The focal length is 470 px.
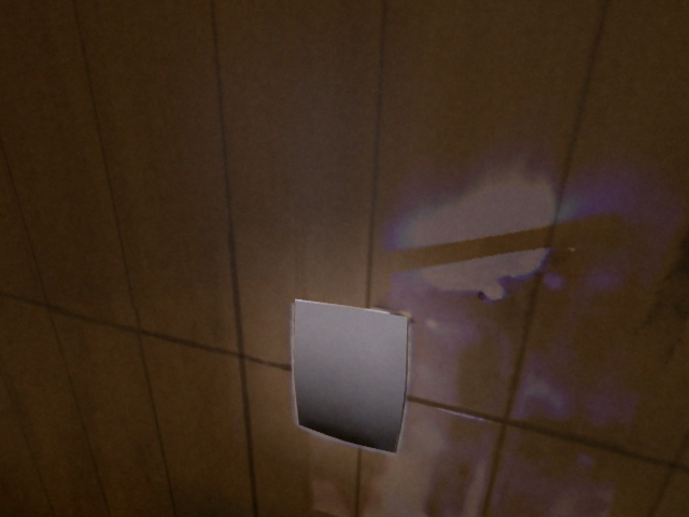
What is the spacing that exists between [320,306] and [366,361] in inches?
1.85

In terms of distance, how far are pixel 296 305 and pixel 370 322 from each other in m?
0.050

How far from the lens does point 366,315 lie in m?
0.291

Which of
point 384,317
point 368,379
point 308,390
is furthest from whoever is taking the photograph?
point 308,390

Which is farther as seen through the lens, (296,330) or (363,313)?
(296,330)

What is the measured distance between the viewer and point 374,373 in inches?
12.10

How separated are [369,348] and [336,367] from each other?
0.102 feet

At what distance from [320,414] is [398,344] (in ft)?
0.299

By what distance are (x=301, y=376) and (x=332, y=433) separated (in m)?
0.051

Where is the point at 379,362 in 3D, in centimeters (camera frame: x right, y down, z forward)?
(2.2, 6.6, 30.2)

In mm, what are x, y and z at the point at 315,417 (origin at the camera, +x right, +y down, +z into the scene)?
(-21, 115, 342)

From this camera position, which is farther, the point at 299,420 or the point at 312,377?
the point at 299,420

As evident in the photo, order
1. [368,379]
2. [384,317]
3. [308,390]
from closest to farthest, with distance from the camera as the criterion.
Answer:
[384,317], [368,379], [308,390]

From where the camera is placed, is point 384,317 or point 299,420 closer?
point 384,317

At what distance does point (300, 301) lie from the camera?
0.304 meters

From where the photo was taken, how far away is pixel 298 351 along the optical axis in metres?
0.322

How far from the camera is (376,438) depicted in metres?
0.331

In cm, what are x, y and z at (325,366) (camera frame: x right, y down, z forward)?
(-1.3, 7.3, 31.9)

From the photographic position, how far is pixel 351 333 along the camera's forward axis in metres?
0.300

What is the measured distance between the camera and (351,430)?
335mm

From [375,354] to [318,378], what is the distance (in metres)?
0.050

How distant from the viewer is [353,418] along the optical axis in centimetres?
33.0

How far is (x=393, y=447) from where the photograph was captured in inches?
12.93
